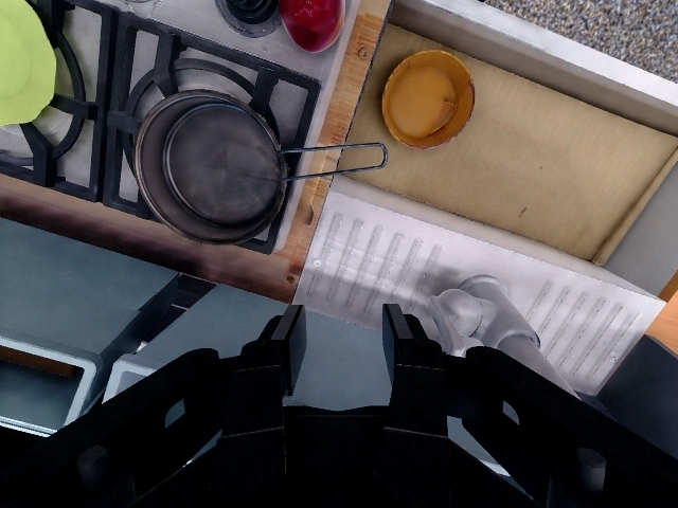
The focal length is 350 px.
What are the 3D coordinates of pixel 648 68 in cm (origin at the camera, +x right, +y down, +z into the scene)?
(63.4, -38.0, 70.9)

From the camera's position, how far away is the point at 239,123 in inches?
9.30

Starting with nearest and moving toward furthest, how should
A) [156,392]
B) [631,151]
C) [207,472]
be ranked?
[207,472], [156,392], [631,151]

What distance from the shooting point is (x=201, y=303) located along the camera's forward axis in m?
0.22

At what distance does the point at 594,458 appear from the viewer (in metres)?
0.07

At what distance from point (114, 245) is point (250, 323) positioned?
171 mm

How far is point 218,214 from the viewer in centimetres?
25.9

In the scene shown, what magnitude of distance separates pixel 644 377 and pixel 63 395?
436 mm

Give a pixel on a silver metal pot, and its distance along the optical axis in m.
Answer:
[207, 198], 0.255 m

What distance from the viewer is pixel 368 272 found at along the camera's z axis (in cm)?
30.8

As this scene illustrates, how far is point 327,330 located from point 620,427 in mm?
186

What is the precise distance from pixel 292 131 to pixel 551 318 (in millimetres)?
281

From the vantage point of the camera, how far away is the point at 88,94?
25.0cm

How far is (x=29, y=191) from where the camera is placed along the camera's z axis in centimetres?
28.8

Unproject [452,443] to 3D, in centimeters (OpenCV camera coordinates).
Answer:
(2.4, 4.0, 7.3)

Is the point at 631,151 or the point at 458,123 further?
the point at 631,151

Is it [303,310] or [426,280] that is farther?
[426,280]

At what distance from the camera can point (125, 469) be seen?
0.08 m

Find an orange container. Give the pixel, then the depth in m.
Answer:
(429, 80), 0.332 m
